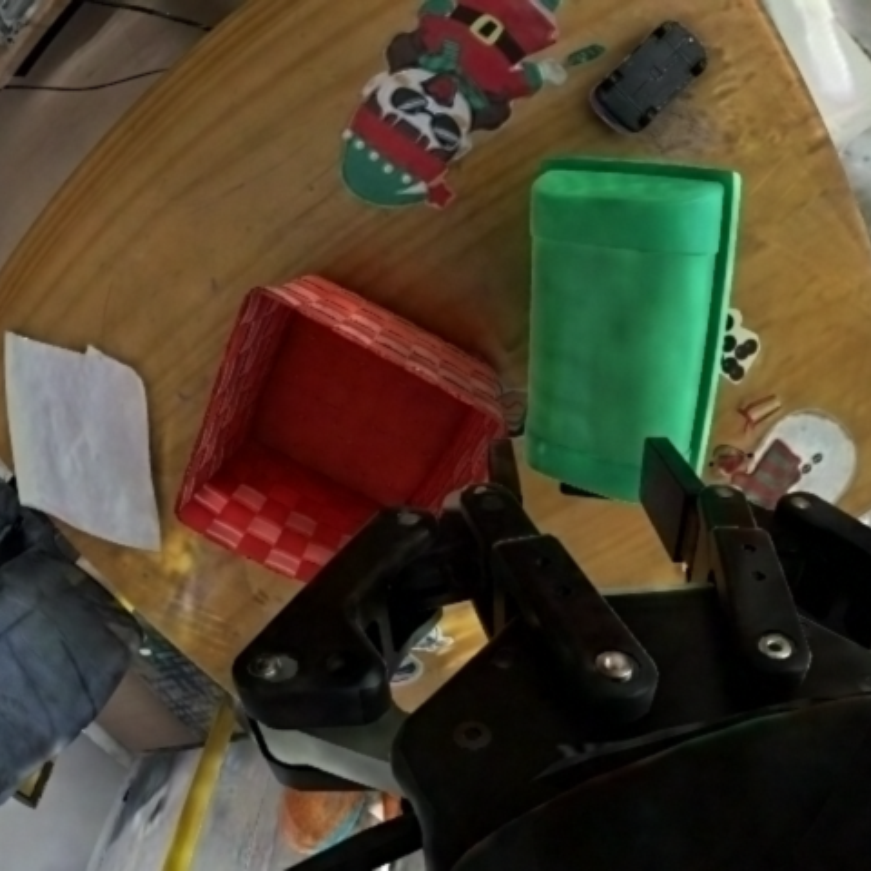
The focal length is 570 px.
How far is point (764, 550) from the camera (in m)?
0.097
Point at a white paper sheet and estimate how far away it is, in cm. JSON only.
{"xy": [97, 440], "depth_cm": 32.9}
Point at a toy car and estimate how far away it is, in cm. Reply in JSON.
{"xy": [623, 106], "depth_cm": 23.8}
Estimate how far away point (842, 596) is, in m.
0.107
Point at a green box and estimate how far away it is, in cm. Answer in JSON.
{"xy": [663, 234], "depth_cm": 16.6}
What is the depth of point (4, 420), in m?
0.322
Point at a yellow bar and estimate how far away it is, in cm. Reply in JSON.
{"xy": [184, 839], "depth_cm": 107.9}
